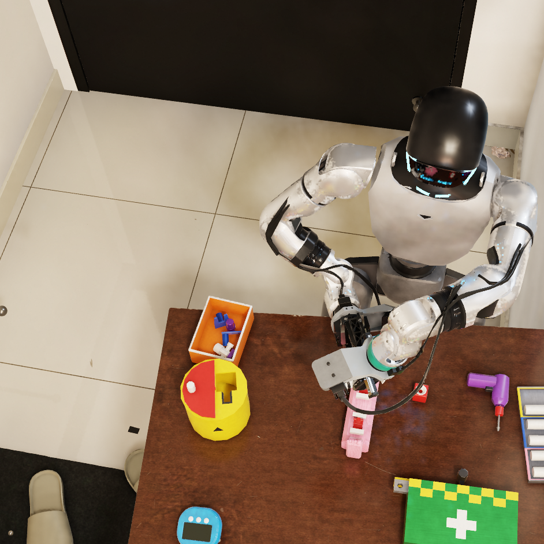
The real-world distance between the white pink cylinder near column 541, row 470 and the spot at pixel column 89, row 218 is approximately 1.7 m.
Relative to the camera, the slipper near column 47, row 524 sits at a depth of 2.3 m.
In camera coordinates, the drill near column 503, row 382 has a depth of 1.7 m.
